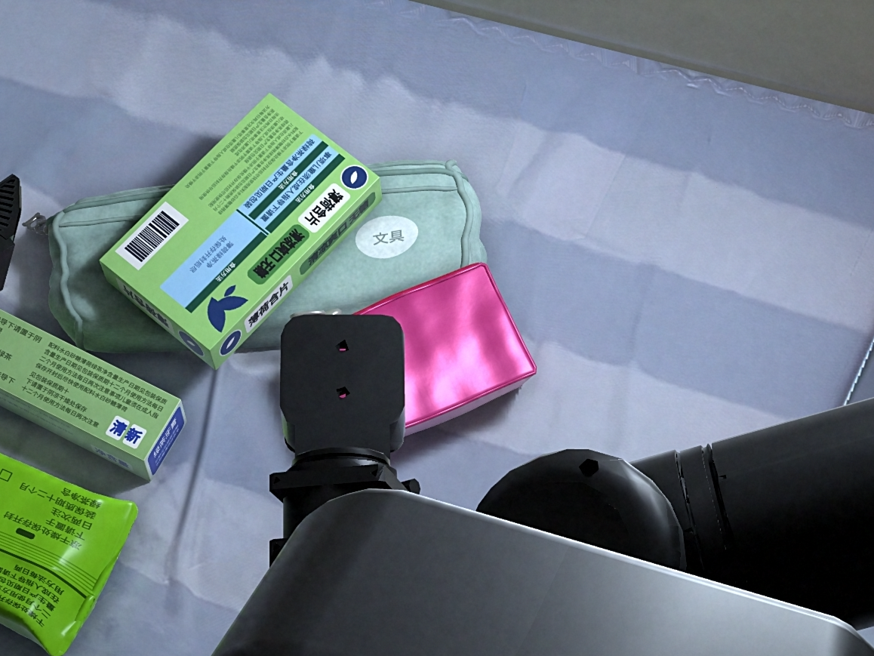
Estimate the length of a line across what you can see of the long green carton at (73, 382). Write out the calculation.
True size ≈ 4.5 cm
Endpoints: (49, 430), (88, 353)
Size in the image = √((88 − 49)² + (430 − 353)²) = 86 px
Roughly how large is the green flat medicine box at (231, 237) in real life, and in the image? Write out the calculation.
True size ≈ 12.6 cm
Endpoints: (153, 319), (329, 138)
Size in the image = √((329 − 153)² + (319 − 138)²) = 252 px
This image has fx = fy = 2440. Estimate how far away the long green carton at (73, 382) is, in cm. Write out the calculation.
Depth = focal length × true size / size in the image = 2440 × 4.5 / 86 = 127.7 cm
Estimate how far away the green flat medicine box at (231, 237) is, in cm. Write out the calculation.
Depth = focal length × true size / size in the image = 2440 × 12.6 / 252 = 122.0 cm
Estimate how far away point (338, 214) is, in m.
1.19
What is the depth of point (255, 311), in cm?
118.2
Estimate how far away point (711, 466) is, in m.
0.81
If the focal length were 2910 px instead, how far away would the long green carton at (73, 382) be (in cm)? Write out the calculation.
Depth = focal length × true size / size in the image = 2910 × 4.5 / 86 = 152.3 cm
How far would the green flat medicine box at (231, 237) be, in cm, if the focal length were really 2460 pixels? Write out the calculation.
Depth = focal length × true size / size in the image = 2460 × 12.6 / 252 = 123.0 cm
